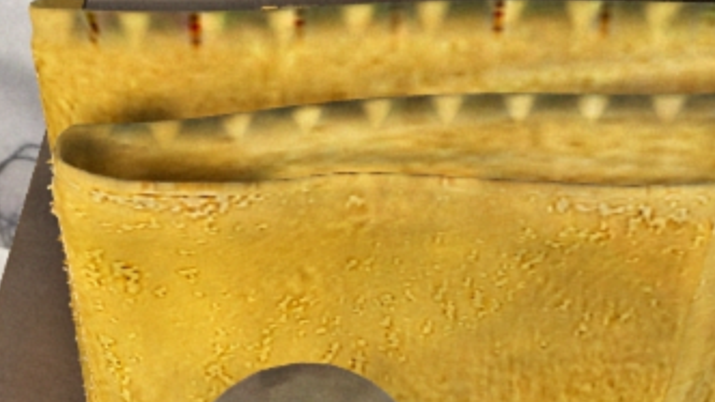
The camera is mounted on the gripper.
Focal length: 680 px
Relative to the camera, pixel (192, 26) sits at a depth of 0.125 m.
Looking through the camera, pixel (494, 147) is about 0.136 m away.
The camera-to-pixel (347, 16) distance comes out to 0.129 m.
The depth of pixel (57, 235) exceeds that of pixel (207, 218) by 0.027 m.
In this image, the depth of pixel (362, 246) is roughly 0.141 m.
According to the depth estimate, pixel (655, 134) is 0.135 m from the camera.
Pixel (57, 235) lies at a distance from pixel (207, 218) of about 0.050 m.
